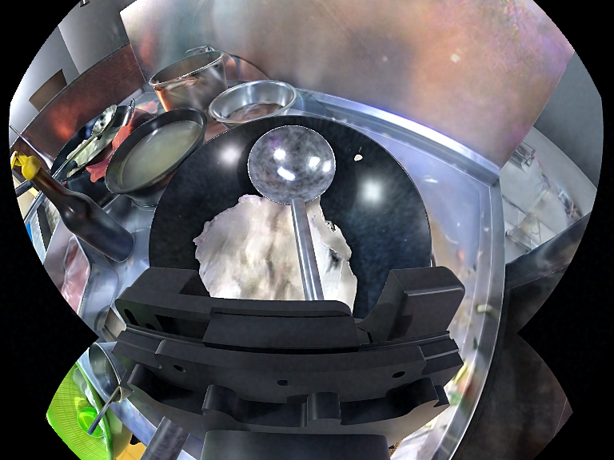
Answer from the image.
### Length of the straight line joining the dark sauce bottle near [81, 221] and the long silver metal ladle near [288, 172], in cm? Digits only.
36.6

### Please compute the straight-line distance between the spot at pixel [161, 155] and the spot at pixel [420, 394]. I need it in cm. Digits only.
55.4

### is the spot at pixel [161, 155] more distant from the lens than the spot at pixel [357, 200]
Yep

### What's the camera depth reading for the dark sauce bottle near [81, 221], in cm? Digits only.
23.2

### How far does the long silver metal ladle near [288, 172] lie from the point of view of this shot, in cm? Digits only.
34.0

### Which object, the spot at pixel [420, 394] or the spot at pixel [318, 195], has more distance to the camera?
spot at pixel [318, 195]

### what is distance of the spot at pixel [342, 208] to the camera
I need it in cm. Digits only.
34.9

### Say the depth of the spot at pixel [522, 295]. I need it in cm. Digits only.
39.3

